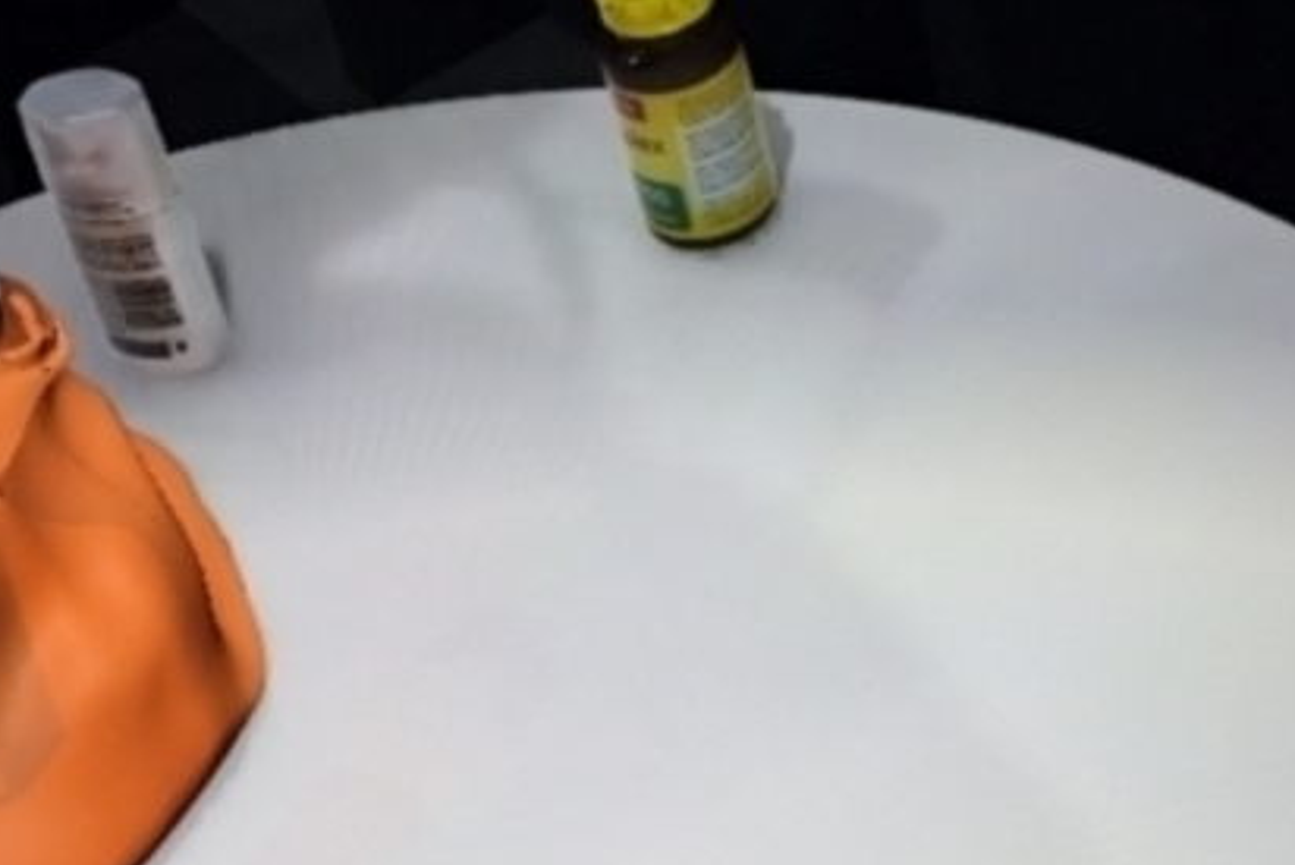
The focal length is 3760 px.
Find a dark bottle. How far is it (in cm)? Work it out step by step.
Position in the image: (671, 143)
Edge pixels: (622, 147), (757, 113)
Size in the image = sqrt((757 - 622)**2 + (147 - 113)**2) = 139 px
Actual size ~ 4.9 cm
Distance from the camera = focal length * actual size / size in the image = 3760 * 4.9 / 139 = 132.5 cm
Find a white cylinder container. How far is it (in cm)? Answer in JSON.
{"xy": [133, 275], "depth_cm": 132.3}
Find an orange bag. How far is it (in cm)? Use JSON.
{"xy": [83, 552], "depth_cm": 116.9}
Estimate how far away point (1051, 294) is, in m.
1.281
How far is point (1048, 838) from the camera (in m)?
1.085
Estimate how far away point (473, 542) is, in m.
1.244
